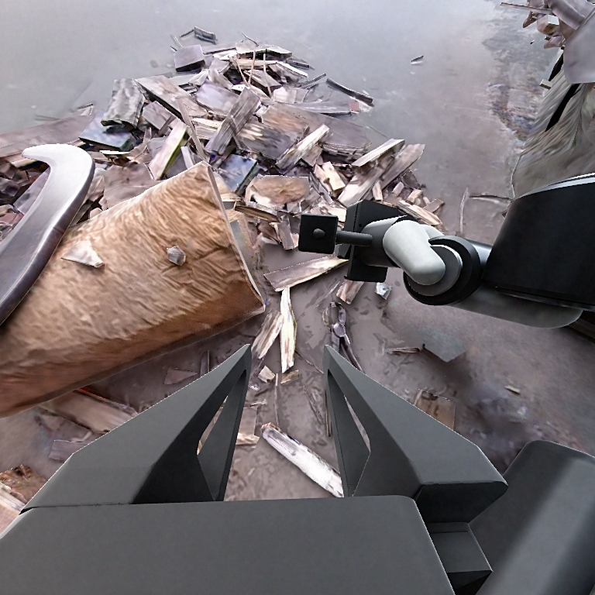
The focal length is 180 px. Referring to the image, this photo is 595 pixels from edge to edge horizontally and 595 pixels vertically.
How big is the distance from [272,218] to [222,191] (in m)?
0.10

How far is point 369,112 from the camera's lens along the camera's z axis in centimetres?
47.8

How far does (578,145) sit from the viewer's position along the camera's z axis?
0.904ft

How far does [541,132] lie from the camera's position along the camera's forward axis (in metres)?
0.41

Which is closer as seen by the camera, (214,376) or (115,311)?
(214,376)

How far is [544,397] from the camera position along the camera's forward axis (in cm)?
27.9

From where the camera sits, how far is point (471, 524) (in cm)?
18.6

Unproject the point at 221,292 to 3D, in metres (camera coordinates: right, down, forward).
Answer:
(-0.079, -0.005, 0.183)

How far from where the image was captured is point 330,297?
12.52 inches

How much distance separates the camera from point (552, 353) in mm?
298

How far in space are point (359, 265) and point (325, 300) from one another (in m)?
0.10

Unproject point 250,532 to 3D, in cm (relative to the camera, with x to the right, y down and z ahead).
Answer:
(-0.8, 3.8, 2.9)

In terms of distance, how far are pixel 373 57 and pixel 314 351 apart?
0.93 metres

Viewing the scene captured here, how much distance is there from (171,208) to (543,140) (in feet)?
2.43

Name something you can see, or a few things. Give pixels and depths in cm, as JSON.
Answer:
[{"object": "curved blade", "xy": [59, 195], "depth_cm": 19.3}, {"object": "wooden chopping log", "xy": [113, 325], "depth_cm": 17.0}, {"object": "chip", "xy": [83, 253], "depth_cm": 17.3}]

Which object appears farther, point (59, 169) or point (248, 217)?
point (248, 217)

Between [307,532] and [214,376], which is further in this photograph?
[214,376]

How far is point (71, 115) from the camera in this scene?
42.9 centimetres
